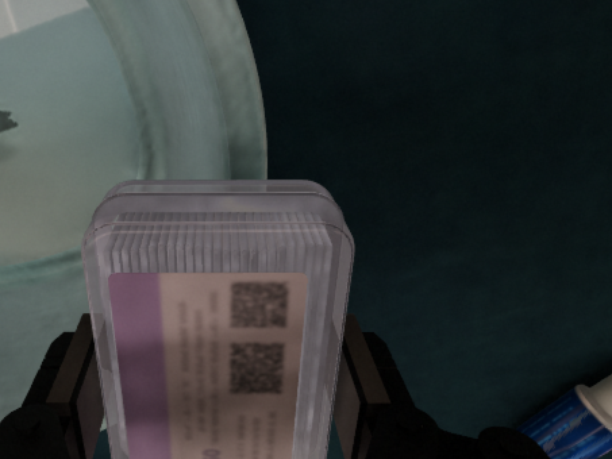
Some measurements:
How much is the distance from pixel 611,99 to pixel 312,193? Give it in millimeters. The actual distance between pixel 611,99 and pixel 312,193 is close to 200 millimeters.
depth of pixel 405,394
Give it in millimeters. From where the picture was taken, pixel 405,394 is about 122 millimeters away.
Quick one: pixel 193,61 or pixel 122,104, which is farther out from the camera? Seen from the camera, of pixel 122,104 and pixel 193,61 the further one is pixel 122,104.
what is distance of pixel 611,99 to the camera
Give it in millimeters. From the viewpoint of this photo, pixel 611,99 is 265 millimeters away.
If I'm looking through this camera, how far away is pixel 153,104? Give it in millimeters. In this image, the depth of pixel 153,104 is roughly 228 millimeters.
